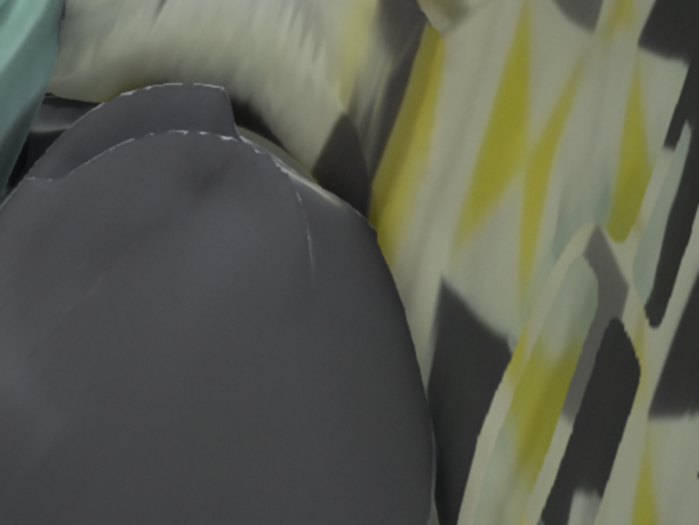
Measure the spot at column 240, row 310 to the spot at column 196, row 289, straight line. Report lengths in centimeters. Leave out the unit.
1.1

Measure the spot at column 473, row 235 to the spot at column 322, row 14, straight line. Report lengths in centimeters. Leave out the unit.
6.3

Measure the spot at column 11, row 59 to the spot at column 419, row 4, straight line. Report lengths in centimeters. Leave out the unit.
9.6

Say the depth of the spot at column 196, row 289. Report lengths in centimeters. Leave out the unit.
32.9

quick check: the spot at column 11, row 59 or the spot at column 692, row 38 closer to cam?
spot at column 11, row 59

